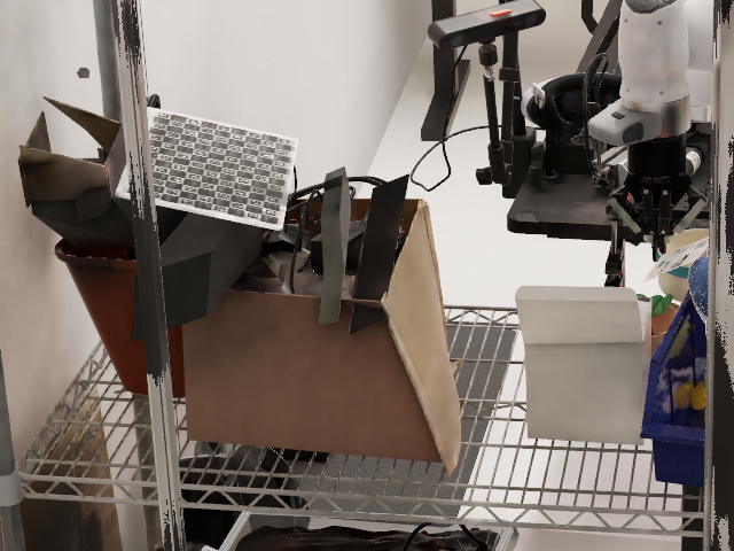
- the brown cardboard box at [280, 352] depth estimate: 2.52 meters.
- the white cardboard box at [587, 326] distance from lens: 2.46 meters.
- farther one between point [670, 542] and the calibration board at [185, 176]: Point [670, 542].
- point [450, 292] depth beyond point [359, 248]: 2.14 meters.
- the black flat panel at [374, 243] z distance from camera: 2.54 meters.
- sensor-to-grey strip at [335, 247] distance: 2.50 meters.
